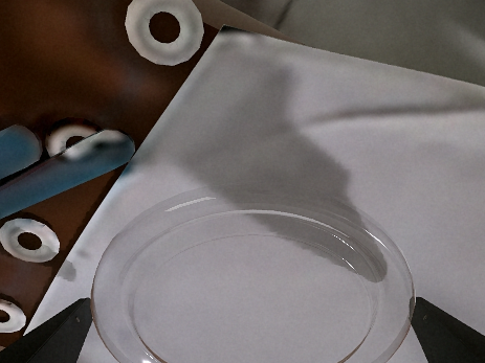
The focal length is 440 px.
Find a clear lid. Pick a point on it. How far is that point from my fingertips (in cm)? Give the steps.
Where the fingertips would meet: at (252, 296), depth ≈ 11.5 cm
Clear lid: at (221, 289), depth ≈ 10.6 cm
Ahead = object depth - fingertip depth = 10.6 - 11.5 = -0.9 cm
Right of the fingertips ≈ -0.8 cm
Down from the fingertips ≈ -0.5 cm
Total distance = √(ahead² + right² + down²) = √((-0.9)² + (-0.8)² + (-0.5)²) = 1.3 cm
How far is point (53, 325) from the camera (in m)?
0.091
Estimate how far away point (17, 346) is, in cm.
8.2
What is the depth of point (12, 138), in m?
0.092
